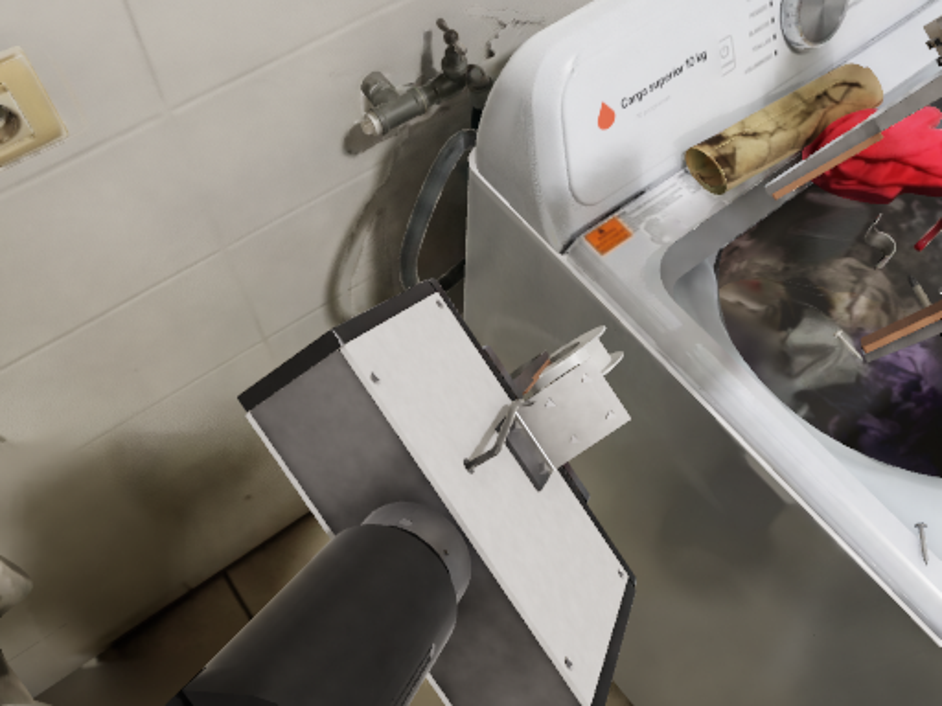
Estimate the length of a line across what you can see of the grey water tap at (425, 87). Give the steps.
True span: about 12.1 cm
Opposite edges: (371, 103), (485, 71)
Span in the image = sqrt((485 - 371)^2 + (103 - 71)^2) = 118 px
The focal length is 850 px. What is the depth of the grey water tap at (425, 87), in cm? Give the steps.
Distance from the camera = focal length * true span / span in the image = 850 * 12.1 / 118 = 87.2 cm
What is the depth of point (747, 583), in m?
0.78
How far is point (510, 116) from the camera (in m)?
0.68
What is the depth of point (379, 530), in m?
0.23
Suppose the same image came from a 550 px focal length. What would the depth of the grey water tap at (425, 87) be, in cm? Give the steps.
Distance from the camera = focal length * true span / span in the image = 550 * 12.1 / 118 = 56.4 cm
